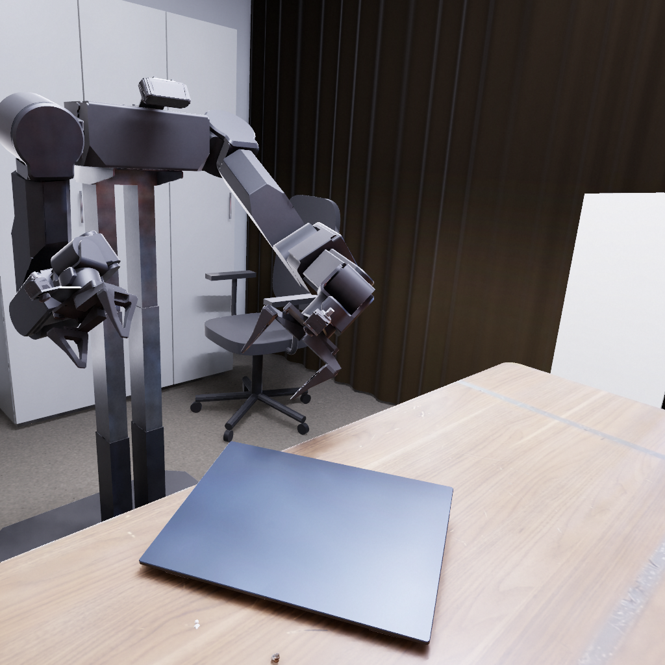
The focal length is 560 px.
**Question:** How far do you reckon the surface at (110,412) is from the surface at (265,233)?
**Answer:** About 0.58 m

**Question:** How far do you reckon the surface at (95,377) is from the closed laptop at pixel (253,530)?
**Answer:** About 0.89 m

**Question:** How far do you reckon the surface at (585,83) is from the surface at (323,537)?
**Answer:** About 2.19 m

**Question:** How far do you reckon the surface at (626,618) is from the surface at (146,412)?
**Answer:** About 1.15 m

